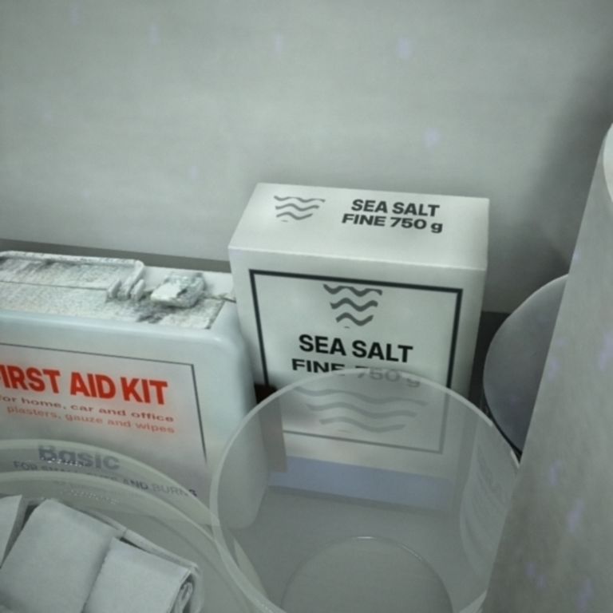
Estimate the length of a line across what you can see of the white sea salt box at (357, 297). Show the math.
Actual size ≈ 10.0 cm
Edge pixels: (234, 293), (482, 302)
Apparent size = √((482 - 234)² + (302 - 293)²) = 248 px
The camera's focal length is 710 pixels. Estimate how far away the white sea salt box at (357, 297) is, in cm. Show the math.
Distance = focal length · actual size / apparent size = 710 · 10.0 / 248 = 28.6 cm
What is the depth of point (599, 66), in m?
0.278
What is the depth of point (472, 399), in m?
0.395
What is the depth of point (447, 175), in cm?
32.6
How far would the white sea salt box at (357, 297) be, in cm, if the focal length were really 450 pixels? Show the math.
Distance = focal length · actual size / apparent size = 450 · 10.0 / 248 = 18.1 cm
